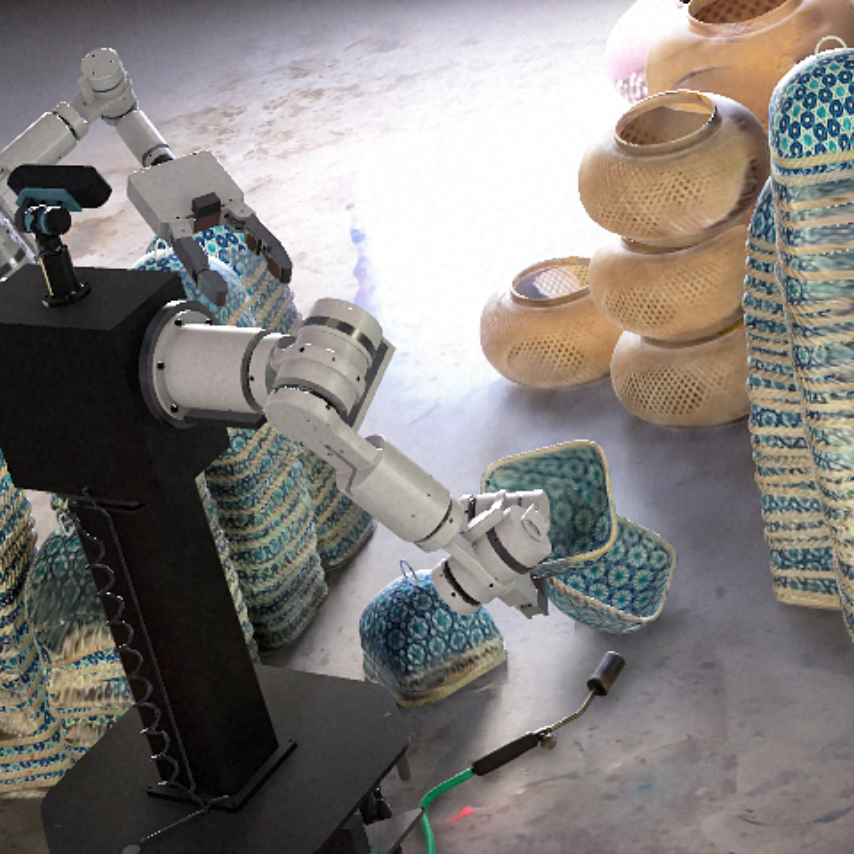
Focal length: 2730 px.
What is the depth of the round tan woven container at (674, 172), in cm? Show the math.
Real size ≈ 30.5 cm
Opposite edges: (674, 91), (674, 247)
Apparent size = 247 − 91 = 156 px
Depth = focal length × real size ÷ apparent size = 2730 × 30.5 ÷ 156 = 533.8 cm
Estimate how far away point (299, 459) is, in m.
5.006
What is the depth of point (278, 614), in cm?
487.3
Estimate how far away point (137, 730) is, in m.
4.339
